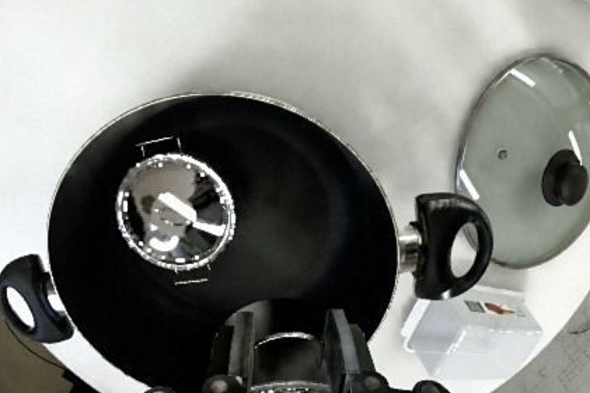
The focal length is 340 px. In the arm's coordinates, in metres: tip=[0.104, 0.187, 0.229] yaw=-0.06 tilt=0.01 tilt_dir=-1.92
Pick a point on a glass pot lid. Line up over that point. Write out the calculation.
Glass pot lid: pixel (540, 101)
Spot straight below the gripper: (277, 197)
Error right in the image ~ 0.246 m
Error up in the image ~ 0.110 m
Image right, in the arm's axes = (cos(yaw), sin(yaw)) = (cos(-0.06), sin(-0.06)) = (0.998, -0.060)
Image up, in the arm's axes = (-sin(yaw), cos(yaw)) = (0.060, 0.998)
Move = error right * image right + error up * image up = 0.246 * (0.998, -0.060) + 0.110 * (0.060, 0.998) = (0.252, 0.095) m
Goal = tip + move = (0.104, 0.187) + (0.252, 0.095) = (0.356, 0.282) m
Length of the move = sqrt(0.252**2 + 0.095**2) = 0.269 m
Already lined up (within 0.02 m)? 0.269 >= 0.02, so no
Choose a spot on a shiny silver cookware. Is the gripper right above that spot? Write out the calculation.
Shiny silver cookware: pixel (188, 219)
Spot straight below the gripper: (277, 197)
Error right in the image ~ -0.071 m
Error up in the image ~ -0.005 m
Image right, in the arm's axes = (cos(yaw), sin(yaw)) = (cos(-0.06), sin(-0.06)) = (0.998, -0.060)
Image up, in the arm's axes = (-sin(yaw), cos(yaw)) = (0.060, 0.998)
Move = error right * image right + error up * image up = -0.071 * (0.998, -0.060) + (-0.005) * (0.060, 0.998) = (-0.071, -0.001) m
Goal = tip + move = (0.104, 0.187) + (-0.071, -0.001) = (0.033, 0.186) m
Length of the move = sqrt((-0.071)**2 + (-0.001)**2) = 0.071 m
Lined up (within 0.02 m)? 0.071 >= 0.02, so no
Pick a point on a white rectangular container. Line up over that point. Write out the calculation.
White rectangular container: pixel (421, 305)
Spot straight below the gripper: (277, 197)
Error right in the image ~ 0.153 m
Error up in the image ~ -0.111 m
Image right, in the arm's axes = (cos(yaw), sin(yaw)) = (cos(-0.06), sin(-0.06)) = (0.998, -0.060)
Image up, in the arm's axes = (-sin(yaw), cos(yaw)) = (0.060, 0.998)
Move = error right * image right + error up * image up = 0.153 * (0.998, -0.060) + (-0.111) * (0.060, 0.998) = (0.146, -0.120) m
Goal = tip + move = (0.104, 0.187) + (0.146, -0.120) = (0.250, 0.067) m
Length of the move = sqrt(0.146**2 + (-0.120)**2) = 0.189 m
Already lined up (within 0.02 m)? 0.189 >= 0.02, so no
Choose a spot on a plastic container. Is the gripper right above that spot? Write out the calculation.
Plastic container: pixel (451, 352)
Spot straight below the gripper: (277, 197)
Error right in the image ~ 0.169 m
Error up in the image ~ -0.127 m
Image right, in the arm's axes = (cos(yaw), sin(yaw)) = (cos(-0.06), sin(-0.06)) = (0.998, -0.060)
Image up, in the arm's axes = (-sin(yaw), cos(yaw)) = (0.060, 0.998)
Move = error right * image right + error up * image up = 0.169 * (0.998, -0.060) + (-0.127) * (0.060, 0.998) = (0.161, -0.137) m
Goal = tip + move = (0.104, 0.187) + (0.161, -0.137) = (0.265, 0.050) m
Length of the move = sqrt(0.161**2 + (-0.137)**2) = 0.211 m
Lined up (within 0.02 m)? 0.211 >= 0.02, so no
